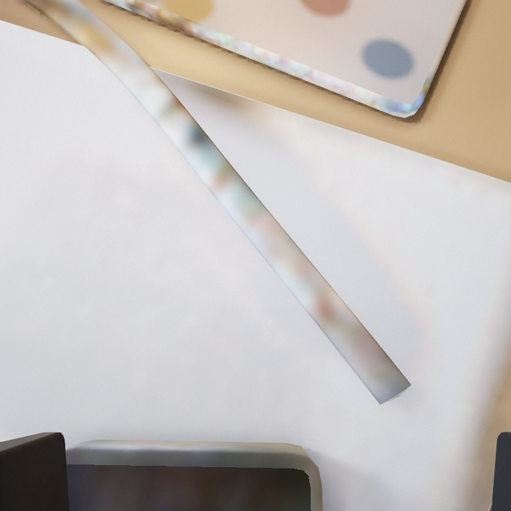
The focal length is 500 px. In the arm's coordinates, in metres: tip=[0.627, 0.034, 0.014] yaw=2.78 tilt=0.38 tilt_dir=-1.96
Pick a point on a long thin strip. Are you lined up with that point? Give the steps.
Long thin strip: pixel (221, 173)
Going straight down, the gripper lands at: (268, 433)
Offset right in the image ≈ -0.012 m
Offset up in the image ≈ 0.067 m
Image right, in the arm's axes = (cos(yaw), sin(yaw)) = (cos(2.78), sin(2.78)) = (-0.935, 0.354)
Image up, in the arm's axes = (-sin(yaw), cos(yaw)) = (-0.354, -0.935)
Move = offset right × image right + offset up × image up = -0.012 × (-0.935, 0.354) + 0.067 × (-0.354, -0.935) = (-0.012, -0.067) m
Goal = tip + move = (0.627, 0.034) + (-0.012, -0.067) = (0.615, -0.033) m
Length of the move = √((-0.012)² + (-0.067)²) = 0.068 m
Lined up (within 0.02 m)? 0.068 ≥ 0.02, so no
